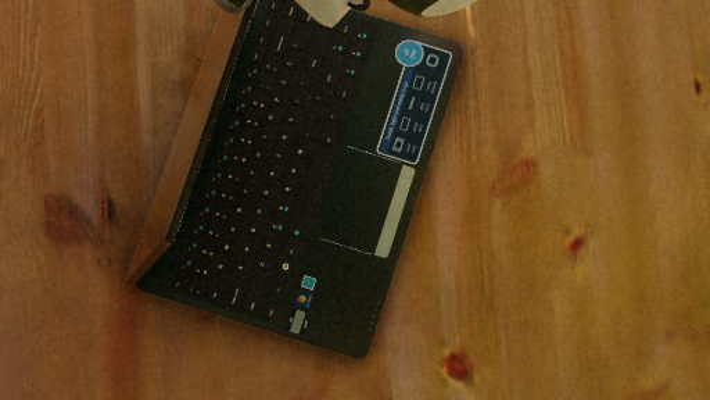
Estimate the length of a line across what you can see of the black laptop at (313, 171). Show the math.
Real size: about 21.6 cm
Opposite edges: (179, 128), (415, 204)
Size in the image = sqrt((415 - 179)^2 + (204 - 128)^2) = 248 px
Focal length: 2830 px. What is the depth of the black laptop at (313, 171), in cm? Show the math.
Depth = focal length * real size / size in the image = 2830 * 21.6 / 248 = 246.5 cm
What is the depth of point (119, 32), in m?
2.475
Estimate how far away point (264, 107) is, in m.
2.421
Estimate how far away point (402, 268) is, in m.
2.398
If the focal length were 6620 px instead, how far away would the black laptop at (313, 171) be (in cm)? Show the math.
Depth = focal length * real size / size in the image = 6620 * 21.6 / 248 = 576.6 cm
